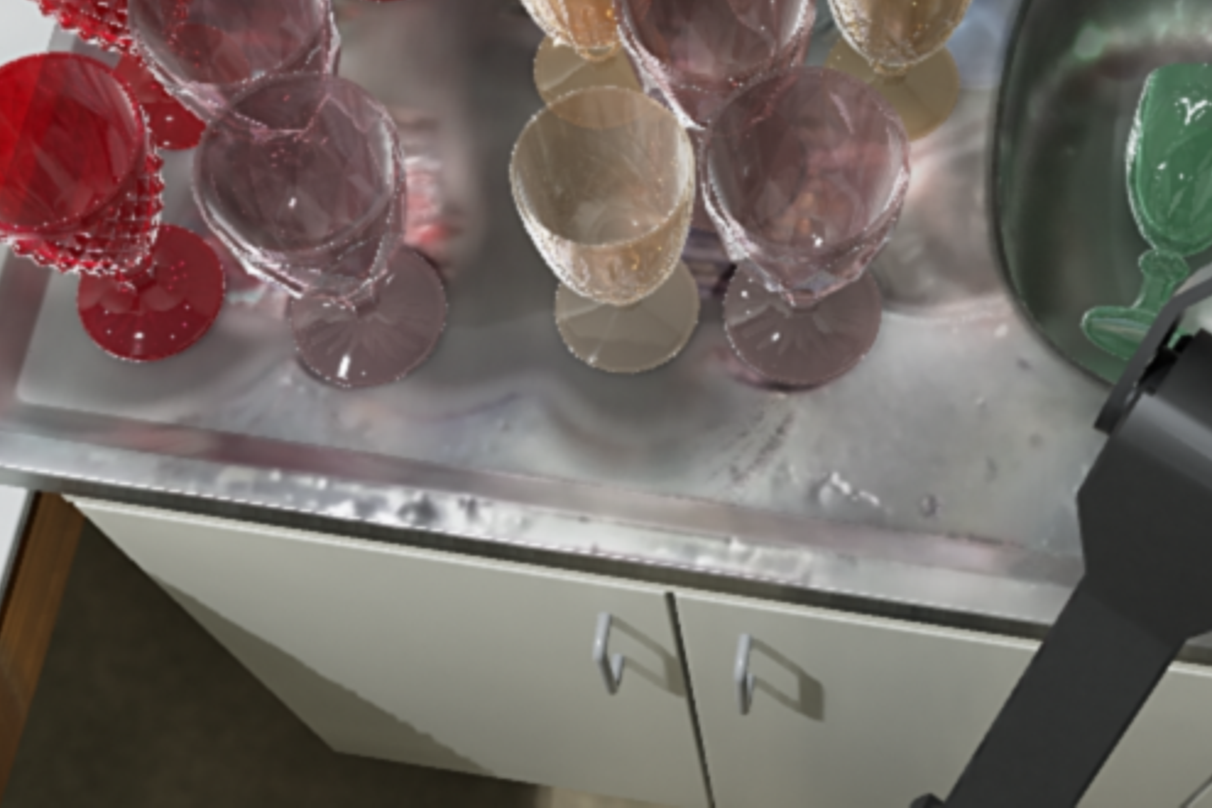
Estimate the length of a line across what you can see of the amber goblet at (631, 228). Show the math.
Real span ≈ 6.9 cm
Edge pixels: (528, 232), (688, 226)
Span in the image = √((688 − 528)² + (232 − 226)²) = 160 px
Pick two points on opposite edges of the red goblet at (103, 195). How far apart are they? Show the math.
Real span ≈ 7.5 cm
Edge pixels: (35, 264), (156, 143)
Span in the image = √((156 − 35)² + (264 − 143)²) = 171 px
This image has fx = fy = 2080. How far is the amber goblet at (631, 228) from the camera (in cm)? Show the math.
Depth = focal length × real span / span in the image = 2080 × 6.9 / 160 = 89.7 cm
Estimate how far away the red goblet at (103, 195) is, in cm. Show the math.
Depth = focal length × real span / span in the image = 2080 × 7.5 / 171 = 91.2 cm
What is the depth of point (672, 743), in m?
1.50
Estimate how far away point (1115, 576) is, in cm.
67.4
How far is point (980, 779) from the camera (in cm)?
73.3
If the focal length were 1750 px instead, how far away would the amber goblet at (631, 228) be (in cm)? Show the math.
Depth = focal length × real span / span in the image = 1750 × 6.9 / 160 = 75.5 cm
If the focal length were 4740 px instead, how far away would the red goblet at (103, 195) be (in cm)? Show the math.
Depth = focal length × real span / span in the image = 4740 × 7.5 / 171 = 207.9 cm
